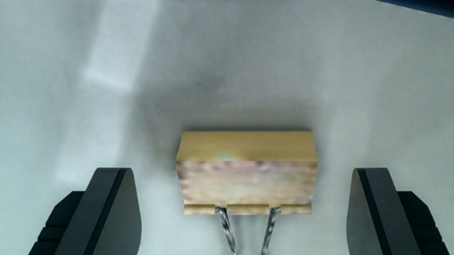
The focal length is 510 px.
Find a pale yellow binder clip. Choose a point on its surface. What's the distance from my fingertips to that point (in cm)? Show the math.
Where the fingertips would meet: at (242, 210), depth ≈ 11.3 cm
Pale yellow binder clip: at (254, 182), depth ≈ 11.8 cm
Ahead = object depth - fingertip depth = 11.8 - 11.3 = 0.5 cm
Right of the fingertips ≈ 0.3 cm
Down from the fingertips ≈ -0.6 cm
Total distance = √(ahead² + right² + down²) = √(0.5² + 0.3² + (-0.6)²) = 0.8 cm
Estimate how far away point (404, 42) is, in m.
0.112
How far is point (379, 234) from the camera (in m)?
0.091
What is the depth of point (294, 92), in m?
0.119
